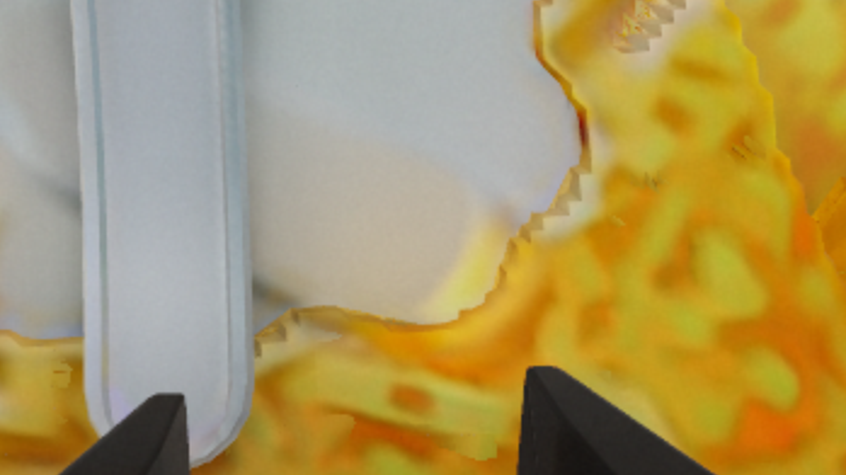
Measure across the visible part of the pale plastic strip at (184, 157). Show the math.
True size: about 2.0 cm
Endpoints: (80, 162), (246, 155)
Apparent size = sqrt((246 - 80)^2 + (162 - 155)^2) = 166 px
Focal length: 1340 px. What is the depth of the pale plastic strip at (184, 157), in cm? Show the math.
Distance from the camera = focal length * true size / apparent size = 1340 * 2.0 / 166 = 16.1 cm
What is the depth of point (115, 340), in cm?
16.1
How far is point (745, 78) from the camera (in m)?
0.162
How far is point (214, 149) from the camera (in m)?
0.163
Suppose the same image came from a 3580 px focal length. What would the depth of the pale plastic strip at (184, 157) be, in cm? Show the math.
Distance from the camera = focal length * true size / apparent size = 3580 * 2.0 / 166 = 43.1 cm
